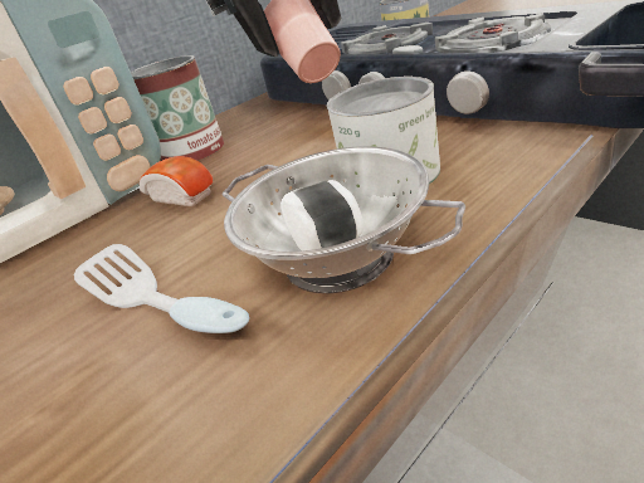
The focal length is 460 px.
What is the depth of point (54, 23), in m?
0.314
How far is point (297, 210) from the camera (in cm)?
21.8
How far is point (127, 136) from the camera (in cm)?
36.4
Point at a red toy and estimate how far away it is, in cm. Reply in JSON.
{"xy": [169, 176], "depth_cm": 32.5}
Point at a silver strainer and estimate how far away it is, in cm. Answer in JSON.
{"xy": [351, 262], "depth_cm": 19.4}
